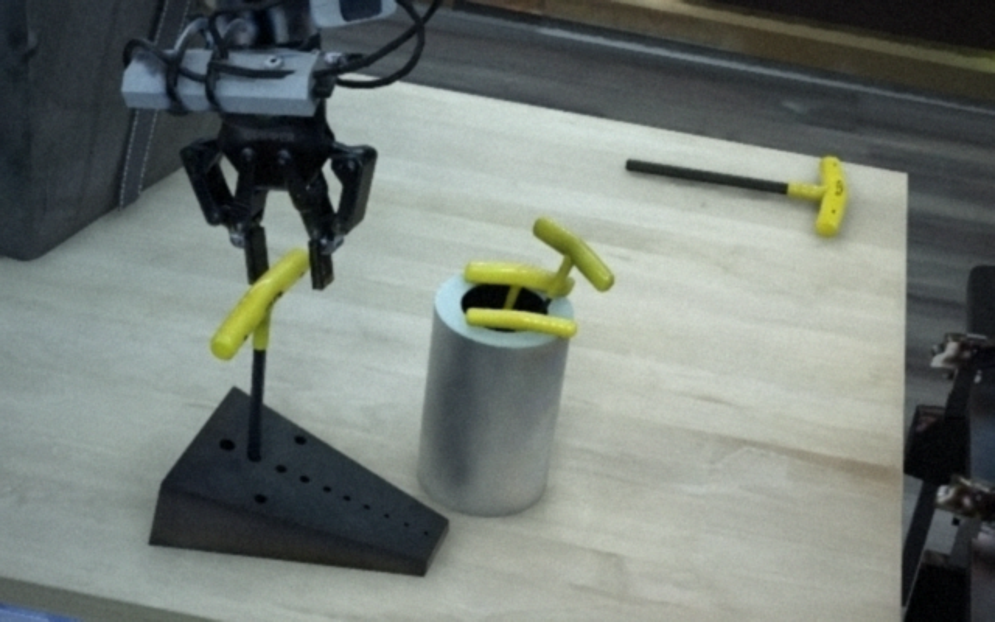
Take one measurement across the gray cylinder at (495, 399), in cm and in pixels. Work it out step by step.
Physical span: about 10.0 cm
Opposite edges: (424, 388), (559, 409)
Span in pixels = sqrt((559 - 424)^2 + (409 - 388)^2) = 137 px
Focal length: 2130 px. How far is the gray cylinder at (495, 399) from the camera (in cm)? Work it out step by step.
Distance from the camera = focal length * physical span / span in pixels = 2130 * 10.0 / 137 = 155.5 cm
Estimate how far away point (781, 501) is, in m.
1.64
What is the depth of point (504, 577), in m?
1.53
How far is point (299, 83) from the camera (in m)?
1.32
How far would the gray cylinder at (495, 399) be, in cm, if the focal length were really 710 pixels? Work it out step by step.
Distance from the camera = focal length * physical span / span in pixels = 710 * 10.0 / 137 = 51.8 cm
